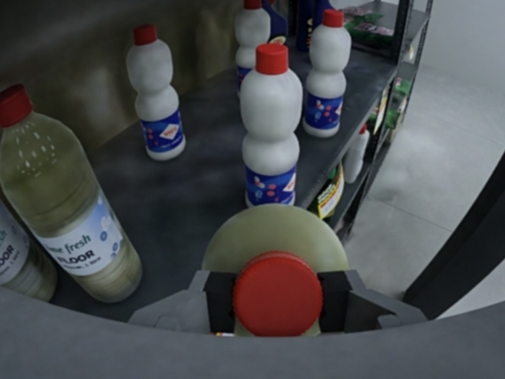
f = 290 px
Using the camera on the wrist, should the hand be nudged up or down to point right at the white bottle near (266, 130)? Up.
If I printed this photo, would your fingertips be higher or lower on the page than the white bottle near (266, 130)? Lower.
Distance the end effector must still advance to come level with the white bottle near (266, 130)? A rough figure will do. Approximately 19 centimeters.
